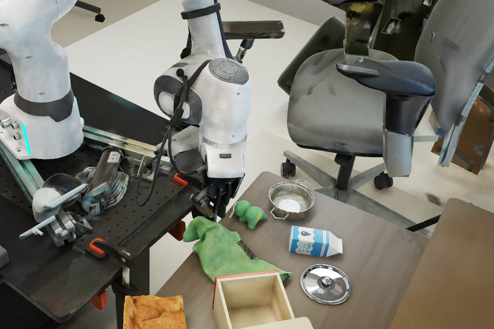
Query: To pick up the silver pot located at (286, 201), how wide is it across?
Result: Approx. 0.10 metres.
Query: Please give distance of the silver pot lid located at (331, 292) from the grey office chair located at (368, 86).
Result: Approx. 0.65 metres.
Query: Any idea how far the silver pot located at (286, 201) is from the green toy located at (245, 212)?
Result: Approx. 0.11 metres.
